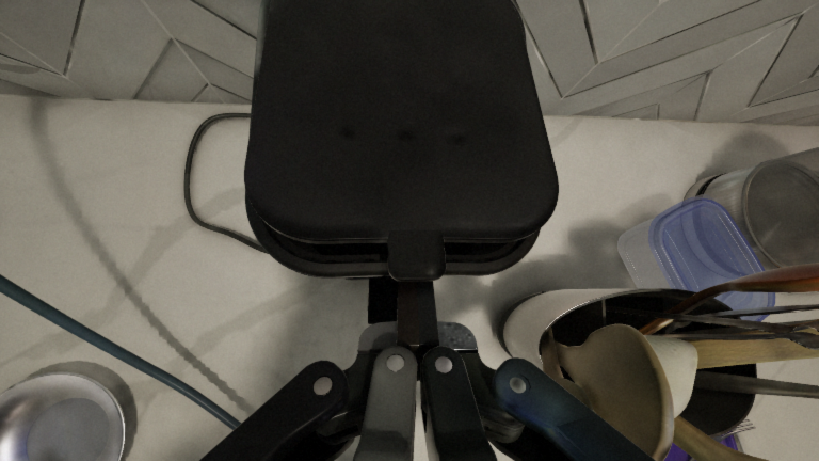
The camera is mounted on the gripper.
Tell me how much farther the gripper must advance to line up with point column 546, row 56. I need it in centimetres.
About 29.3 cm.
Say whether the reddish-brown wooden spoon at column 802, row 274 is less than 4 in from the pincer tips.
No.
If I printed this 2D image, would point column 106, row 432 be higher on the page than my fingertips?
No.
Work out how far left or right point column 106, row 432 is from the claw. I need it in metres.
0.320 m to the left.
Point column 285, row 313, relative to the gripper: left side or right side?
Left.
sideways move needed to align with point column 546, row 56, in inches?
5.9 in to the right.
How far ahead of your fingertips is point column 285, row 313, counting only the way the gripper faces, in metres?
About 0.146 m.
